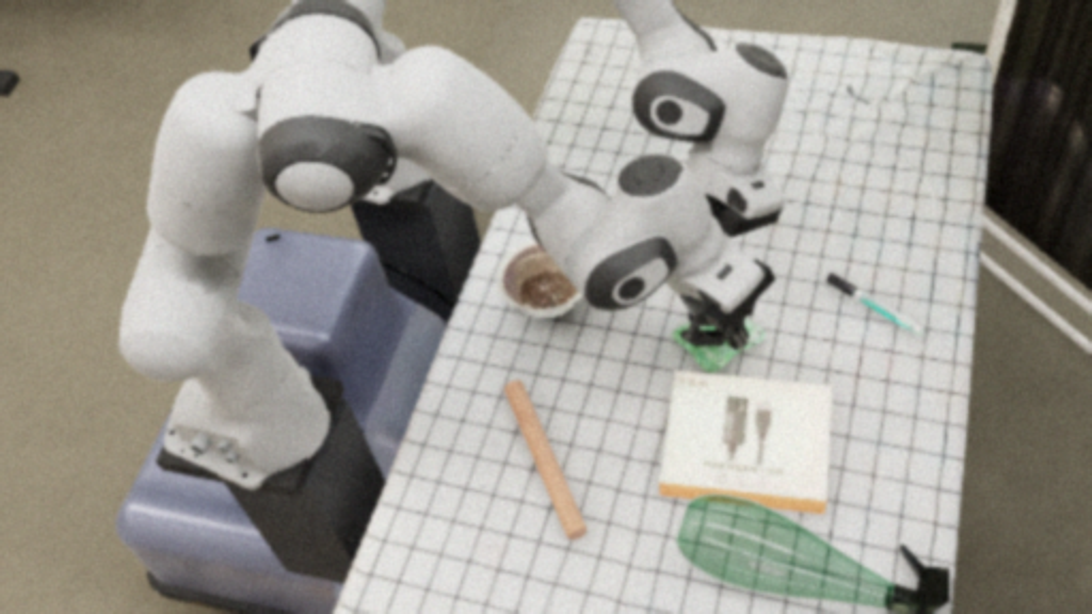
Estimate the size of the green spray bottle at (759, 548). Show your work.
True size ≈ 25.1 cm
Endpoints: (680, 522), (893, 593)
Apparent size = sqrt((893 - 680)^2 + (593 - 522)^2) = 225 px
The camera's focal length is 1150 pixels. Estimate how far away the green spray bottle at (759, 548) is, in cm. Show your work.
Distance from the camera = focal length * true size / apparent size = 1150 * 25.1 / 225 = 128.3 cm
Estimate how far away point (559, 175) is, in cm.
129.9
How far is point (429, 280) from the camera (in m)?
1.95
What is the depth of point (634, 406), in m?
1.52
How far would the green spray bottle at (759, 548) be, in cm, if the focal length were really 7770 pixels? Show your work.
Distance from the camera = focal length * true size / apparent size = 7770 * 25.1 / 225 = 866.8 cm
